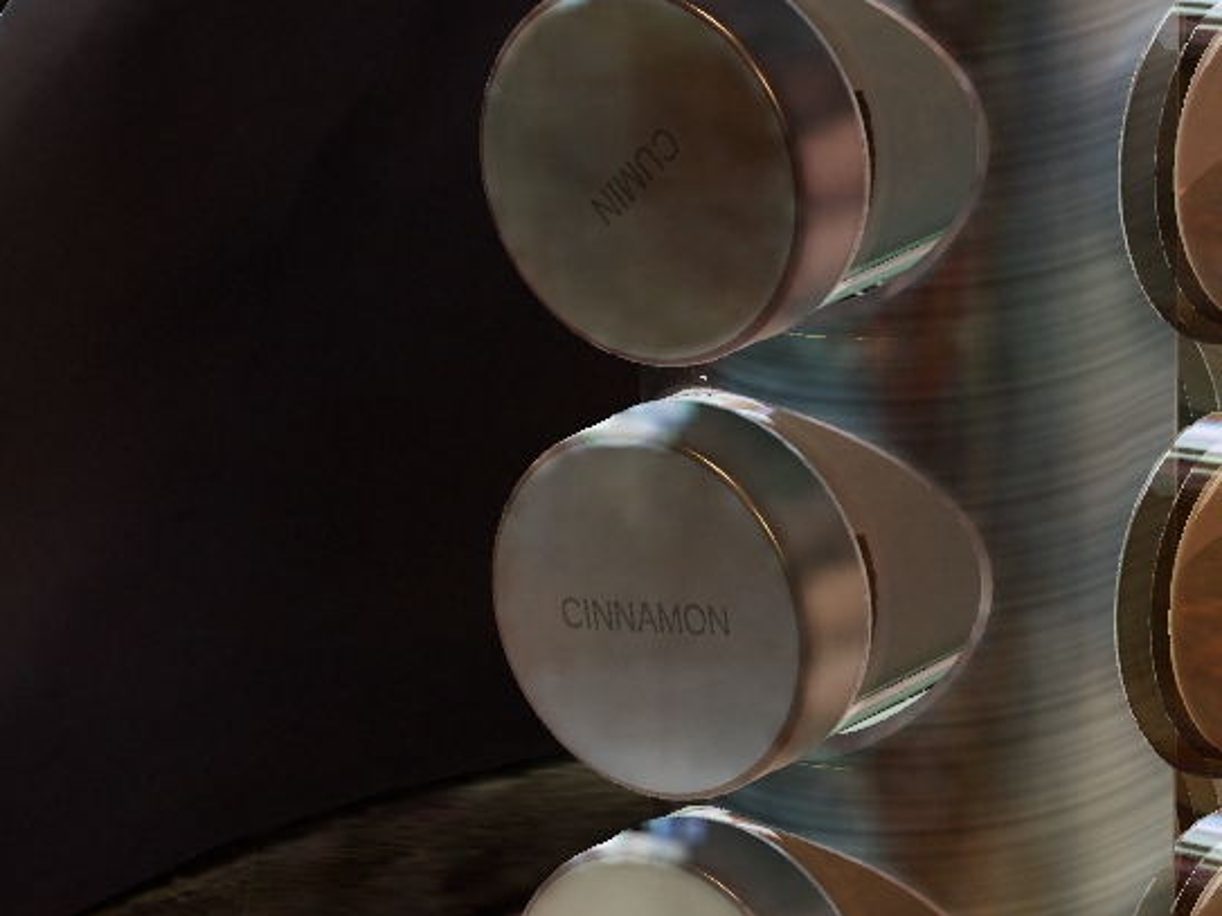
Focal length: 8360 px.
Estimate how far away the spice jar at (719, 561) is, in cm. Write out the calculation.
Real size: about 4.4 cm
Opposite edges: (641, 405), (813, 749)
Size in the image = sqrt((813 - 641)^2 + (749 - 405)^2) = 385 px
Depth = focal length * real size / size in the image = 8360 * 4.4 / 385 = 95.5 cm
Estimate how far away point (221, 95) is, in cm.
110.4
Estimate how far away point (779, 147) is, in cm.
91.0
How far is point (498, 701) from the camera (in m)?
1.16
